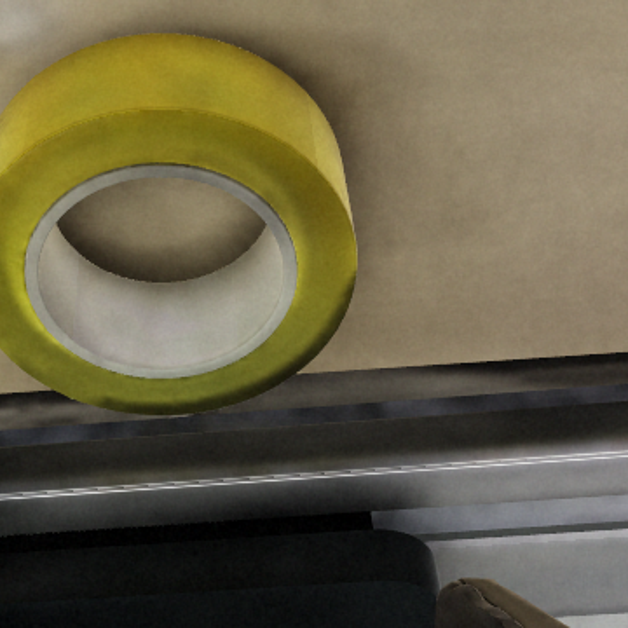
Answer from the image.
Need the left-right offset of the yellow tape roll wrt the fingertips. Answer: The lateral shift required before the jaws line up with the yellow tape roll is 0.002 m right.
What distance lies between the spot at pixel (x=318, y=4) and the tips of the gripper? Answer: Distance from the claw tips to the spot at pixel (x=318, y=4) is estimated at 0.069 m.
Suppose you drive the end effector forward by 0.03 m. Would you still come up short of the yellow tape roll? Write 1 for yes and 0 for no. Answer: 1
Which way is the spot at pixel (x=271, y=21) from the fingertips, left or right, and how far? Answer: Laterally, the spot at pixel (x=271, y=21) lies away from the gripper tips by 0.019 m right.
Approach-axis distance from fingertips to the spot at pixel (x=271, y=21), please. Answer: The spot at pixel (x=271, y=21) lies ahead of the gripper tips, along the gripper axis, by 0.055 m.
